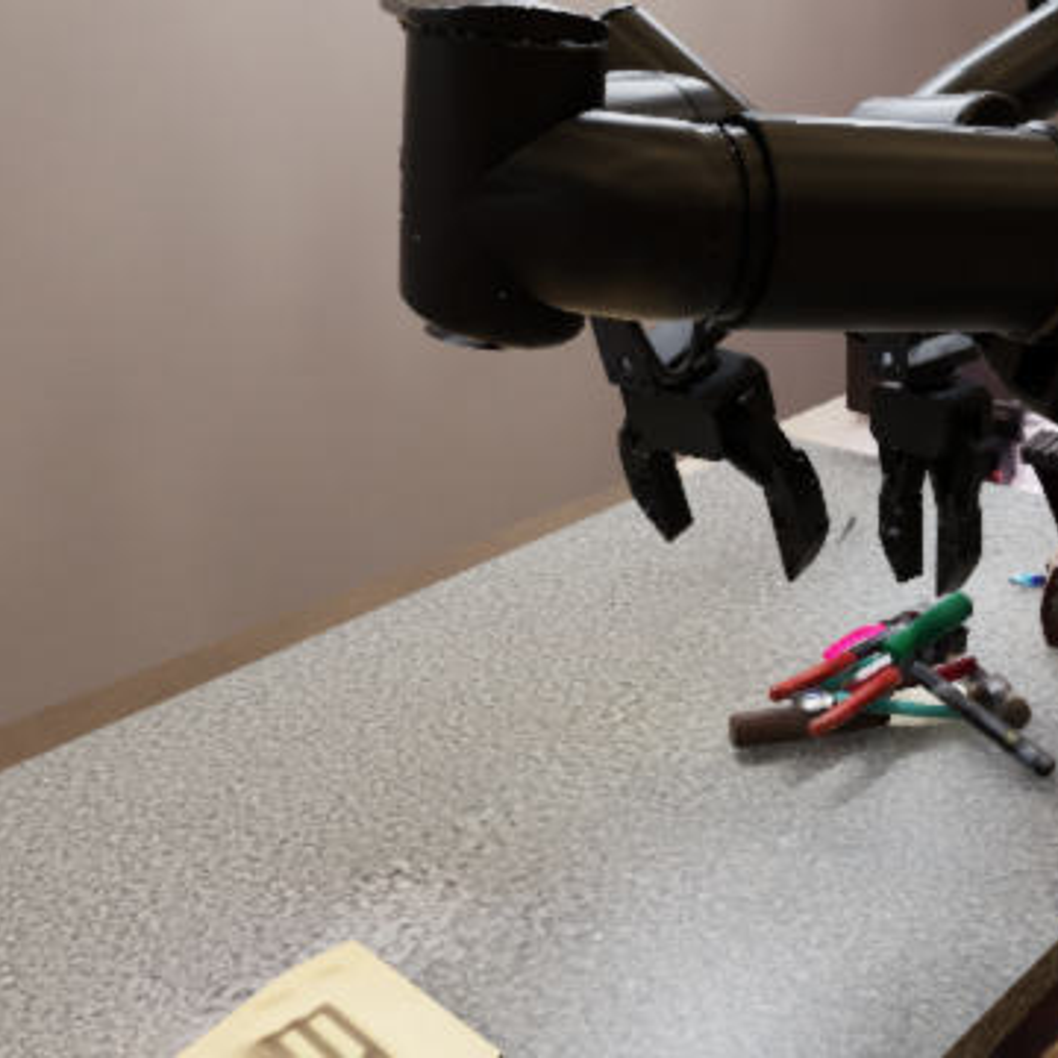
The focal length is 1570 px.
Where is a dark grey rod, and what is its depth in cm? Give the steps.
Location: (997, 733)
Edges: (912, 667), (1053, 772)
Apparent size = sqrt((1053 - 912)**2 + (772 - 667)**2) = 176 px
Physical size ~ 14.2 cm
Distance from the camera = focal length * physical size / apparent size = 1570 * 14.2 / 176 = 126.7 cm
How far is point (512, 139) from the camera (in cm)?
57.3
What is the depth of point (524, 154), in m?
0.573
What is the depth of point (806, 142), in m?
0.589
